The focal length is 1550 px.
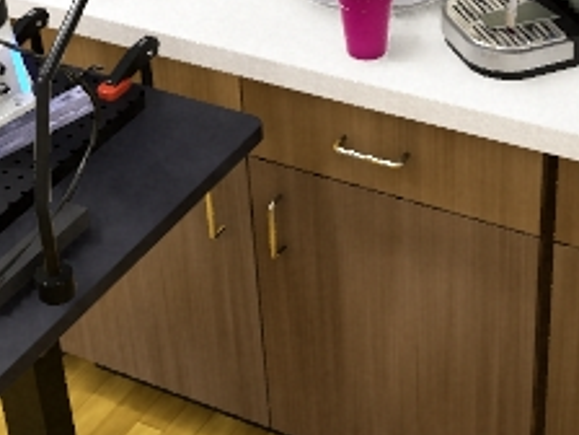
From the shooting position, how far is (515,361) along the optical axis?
224.9 cm

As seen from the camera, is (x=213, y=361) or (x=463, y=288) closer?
(x=463, y=288)

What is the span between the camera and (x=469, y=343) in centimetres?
227.7

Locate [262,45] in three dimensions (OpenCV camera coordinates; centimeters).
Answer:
(-3.8, -24.0, 215.8)

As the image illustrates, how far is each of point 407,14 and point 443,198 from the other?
0.27m

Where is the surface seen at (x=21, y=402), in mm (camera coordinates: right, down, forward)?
(-390, 269, 2263)

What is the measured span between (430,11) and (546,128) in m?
0.33

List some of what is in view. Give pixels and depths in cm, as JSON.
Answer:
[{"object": "cupboard door", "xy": [435, 317], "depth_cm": 228.3}, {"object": "magenta plastic cup", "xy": [360, 6], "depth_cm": 204.5}]

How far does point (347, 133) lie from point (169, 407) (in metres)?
0.87

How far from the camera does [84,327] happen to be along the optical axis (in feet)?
9.01

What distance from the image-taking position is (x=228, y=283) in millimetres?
2479

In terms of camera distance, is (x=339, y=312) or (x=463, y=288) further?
(x=339, y=312)

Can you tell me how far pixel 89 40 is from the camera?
233.5 centimetres

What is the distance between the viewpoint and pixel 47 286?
1741 millimetres

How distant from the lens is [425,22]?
2.18 metres

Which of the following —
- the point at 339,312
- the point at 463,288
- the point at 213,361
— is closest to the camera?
the point at 463,288

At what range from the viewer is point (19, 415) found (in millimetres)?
2286

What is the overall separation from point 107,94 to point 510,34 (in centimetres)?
54.0
